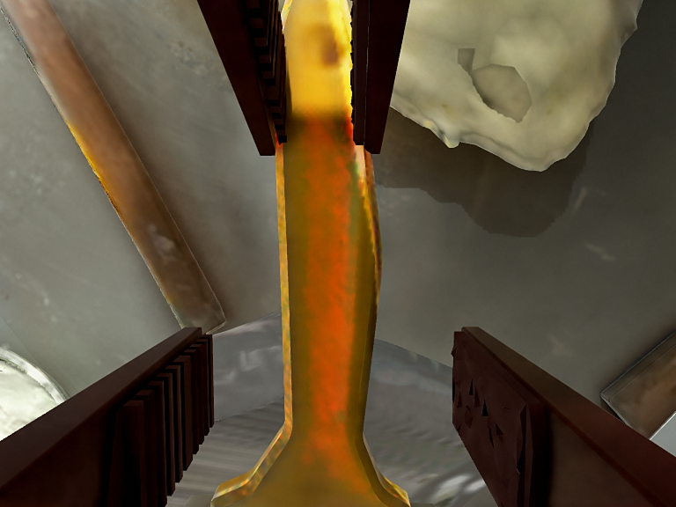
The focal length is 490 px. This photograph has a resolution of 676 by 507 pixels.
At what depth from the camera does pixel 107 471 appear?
65 mm

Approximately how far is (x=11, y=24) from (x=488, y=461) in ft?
1.156

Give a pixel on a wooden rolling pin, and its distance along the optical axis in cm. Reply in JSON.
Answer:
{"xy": [73, 92], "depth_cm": 29.4}

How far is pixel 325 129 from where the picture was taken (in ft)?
0.372

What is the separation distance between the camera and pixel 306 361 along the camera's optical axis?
11.6cm

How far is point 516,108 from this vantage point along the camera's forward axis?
252 mm

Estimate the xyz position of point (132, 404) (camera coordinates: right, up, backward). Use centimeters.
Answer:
(-2.8, -2.1, -6.8)

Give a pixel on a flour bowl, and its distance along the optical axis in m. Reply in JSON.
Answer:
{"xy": [49, 385], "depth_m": 0.292}

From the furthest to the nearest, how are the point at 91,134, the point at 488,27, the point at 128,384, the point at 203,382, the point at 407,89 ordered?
the point at 91,134 > the point at 407,89 > the point at 488,27 > the point at 203,382 > the point at 128,384

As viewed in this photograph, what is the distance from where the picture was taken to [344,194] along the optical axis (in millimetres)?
114

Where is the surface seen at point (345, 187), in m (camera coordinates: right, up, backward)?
(0.002, 0.015, -0.114)

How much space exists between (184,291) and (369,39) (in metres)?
0.244

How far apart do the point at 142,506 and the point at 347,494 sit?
6.1 cm

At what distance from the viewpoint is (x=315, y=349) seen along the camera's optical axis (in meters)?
0.116

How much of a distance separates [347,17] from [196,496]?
12.4 centimetres

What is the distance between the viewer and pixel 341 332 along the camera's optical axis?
0.379 feet

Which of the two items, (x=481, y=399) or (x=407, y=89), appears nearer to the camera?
(x=481, y=399)

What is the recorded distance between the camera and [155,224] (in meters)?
0.298

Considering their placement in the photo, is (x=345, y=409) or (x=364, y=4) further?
(x=345, y=409)
